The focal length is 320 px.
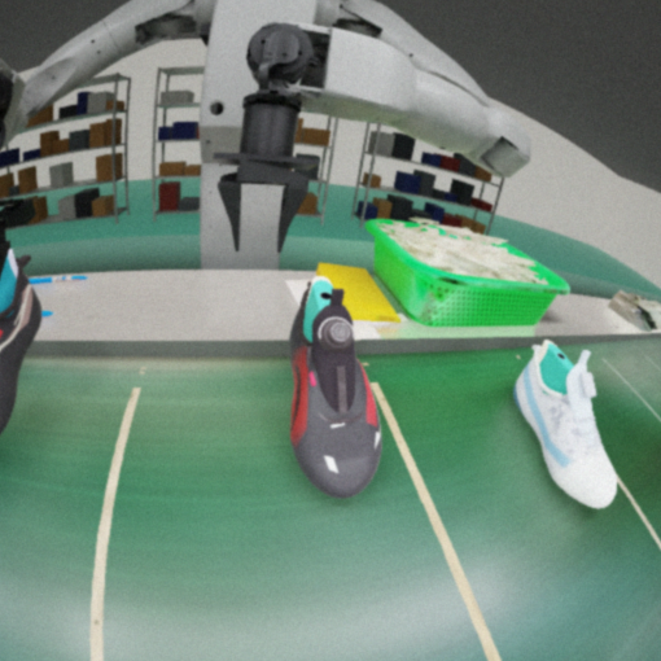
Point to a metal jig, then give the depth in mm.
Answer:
(642,314), 738 mm

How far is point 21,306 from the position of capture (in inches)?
9.53

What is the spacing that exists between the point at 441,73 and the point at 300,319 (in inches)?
21.17

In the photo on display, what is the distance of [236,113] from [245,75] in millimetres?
74

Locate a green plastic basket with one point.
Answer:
[473, 296]

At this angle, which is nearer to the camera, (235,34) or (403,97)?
(403,97)

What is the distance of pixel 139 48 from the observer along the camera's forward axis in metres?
0.408

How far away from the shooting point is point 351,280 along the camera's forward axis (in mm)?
590

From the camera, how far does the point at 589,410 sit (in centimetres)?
30.3

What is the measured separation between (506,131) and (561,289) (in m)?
0.308

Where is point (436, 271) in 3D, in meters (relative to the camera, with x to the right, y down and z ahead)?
(0.150, -0.084, 0.437)

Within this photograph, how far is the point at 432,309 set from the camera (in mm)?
492

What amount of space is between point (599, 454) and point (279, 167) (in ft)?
1.596

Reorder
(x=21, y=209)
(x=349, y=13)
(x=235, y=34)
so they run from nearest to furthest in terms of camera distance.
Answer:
(x=21, y=209), (x=235, y=34), (x=349, y=13)

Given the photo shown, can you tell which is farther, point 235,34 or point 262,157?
point 235,34

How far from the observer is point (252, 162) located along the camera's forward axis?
0.273m

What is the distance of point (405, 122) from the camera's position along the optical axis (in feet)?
1.139

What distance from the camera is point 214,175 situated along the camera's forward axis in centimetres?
58.0

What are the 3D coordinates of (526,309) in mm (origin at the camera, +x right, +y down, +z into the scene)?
(376, -41, 540)
